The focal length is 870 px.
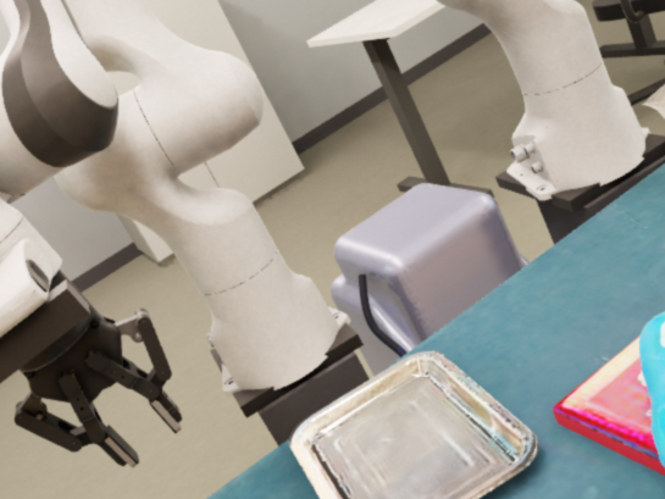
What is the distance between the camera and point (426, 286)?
3.984 ft

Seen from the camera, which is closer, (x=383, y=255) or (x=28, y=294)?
(x=28, y=294)

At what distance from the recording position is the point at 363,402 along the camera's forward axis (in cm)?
95.3

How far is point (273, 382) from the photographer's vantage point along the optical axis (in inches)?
41.73

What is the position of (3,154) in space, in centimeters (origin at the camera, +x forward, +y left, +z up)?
(66.5, 25.2, 7.3)

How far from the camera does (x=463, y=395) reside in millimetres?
876

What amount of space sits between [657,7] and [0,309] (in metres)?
2.674

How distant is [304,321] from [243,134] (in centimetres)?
24.1

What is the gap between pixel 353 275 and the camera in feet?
4.339

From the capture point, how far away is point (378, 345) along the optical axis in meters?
1.350

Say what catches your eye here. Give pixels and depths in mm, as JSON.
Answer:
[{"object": "silver tray", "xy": [397, 486], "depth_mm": 810}]

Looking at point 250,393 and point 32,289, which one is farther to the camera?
point 250,393

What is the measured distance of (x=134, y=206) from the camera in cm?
98.1

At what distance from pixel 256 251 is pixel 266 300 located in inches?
2.37

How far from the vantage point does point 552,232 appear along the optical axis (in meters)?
1.277

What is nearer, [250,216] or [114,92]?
[114,92]

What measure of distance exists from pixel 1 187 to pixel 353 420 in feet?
1.465

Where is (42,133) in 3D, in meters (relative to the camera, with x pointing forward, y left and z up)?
(0.650, 0.217, 0.086)
